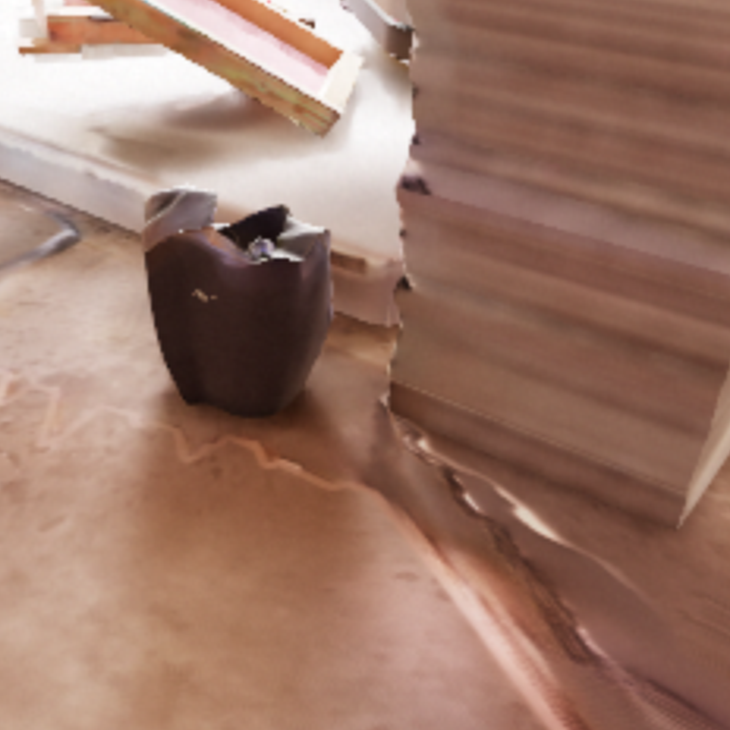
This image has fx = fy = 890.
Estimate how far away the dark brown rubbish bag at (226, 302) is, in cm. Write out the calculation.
True span ≈ 14.4 cm
Endpoints: (151, 302), (329, 302)
Span in the image = 329 - 151 = 178 px
Depth = focal length × true span / span in the image = 890 × 14.4 / 178 = 72.0 cm
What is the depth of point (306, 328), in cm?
72.3
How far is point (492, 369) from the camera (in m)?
0.690
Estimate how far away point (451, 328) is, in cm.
69.5
